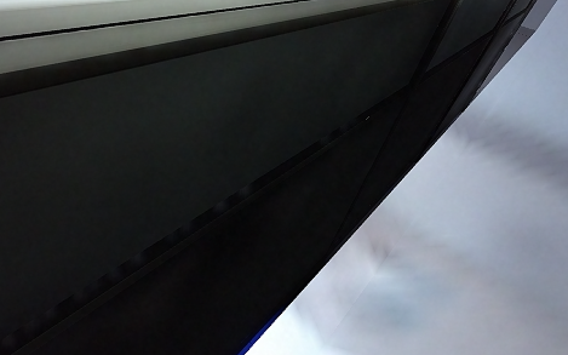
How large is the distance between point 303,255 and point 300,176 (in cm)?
53.7

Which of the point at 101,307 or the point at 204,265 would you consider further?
the point at 204,265

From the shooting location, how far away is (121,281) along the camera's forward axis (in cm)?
38.2

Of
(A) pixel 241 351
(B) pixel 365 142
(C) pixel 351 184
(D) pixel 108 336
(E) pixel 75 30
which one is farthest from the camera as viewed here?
(A) pixel 241 351

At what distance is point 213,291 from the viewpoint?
656 mm

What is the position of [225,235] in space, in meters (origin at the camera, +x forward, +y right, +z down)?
(0.555, -0.095, 0.095)

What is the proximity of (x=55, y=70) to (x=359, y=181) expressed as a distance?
1.09 metres

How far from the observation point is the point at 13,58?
0.582ft

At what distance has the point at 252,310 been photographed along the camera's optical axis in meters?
1.02

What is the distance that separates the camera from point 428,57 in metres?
1.00

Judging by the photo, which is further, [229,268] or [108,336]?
[229,268]

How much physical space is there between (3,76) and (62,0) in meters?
0.06

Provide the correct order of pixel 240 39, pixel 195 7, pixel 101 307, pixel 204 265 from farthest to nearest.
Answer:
pixel 204 265 > pixel 101 307 > pixel 240 39 > pixel 195 7

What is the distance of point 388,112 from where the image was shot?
38.71 inches

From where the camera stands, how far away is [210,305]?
68.7 cm

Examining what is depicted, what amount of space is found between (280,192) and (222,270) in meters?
0.18

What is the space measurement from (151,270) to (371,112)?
0.63 m

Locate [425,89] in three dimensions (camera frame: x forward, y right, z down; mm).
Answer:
(1262, 485, -306)

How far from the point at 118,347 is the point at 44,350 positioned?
0.14 m

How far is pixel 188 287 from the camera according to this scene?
54.9 cm

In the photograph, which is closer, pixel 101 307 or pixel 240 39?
pixel 240 39

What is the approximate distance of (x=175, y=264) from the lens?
0.47 m

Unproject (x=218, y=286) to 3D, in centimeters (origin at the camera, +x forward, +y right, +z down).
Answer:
(66.3, -12.8, 21.2)
